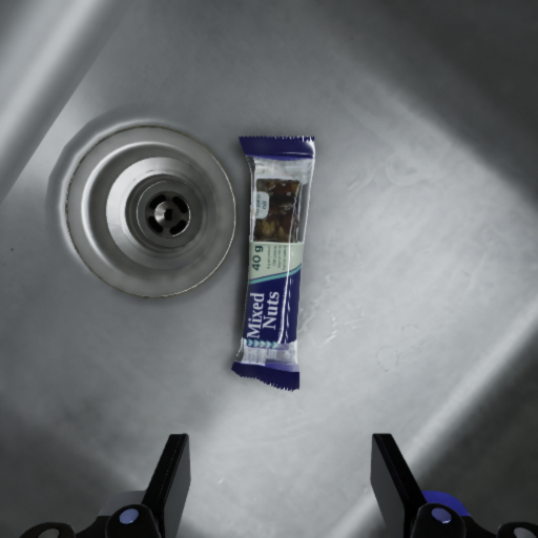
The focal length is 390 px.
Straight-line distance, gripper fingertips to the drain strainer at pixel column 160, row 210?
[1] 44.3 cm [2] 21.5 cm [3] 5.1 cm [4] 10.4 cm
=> [2] 21.5 cm
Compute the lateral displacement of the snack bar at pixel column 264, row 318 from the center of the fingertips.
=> left 0.8 cm
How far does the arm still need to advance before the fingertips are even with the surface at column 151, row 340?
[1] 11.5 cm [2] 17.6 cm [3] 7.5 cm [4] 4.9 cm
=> [1] 11.5 cm
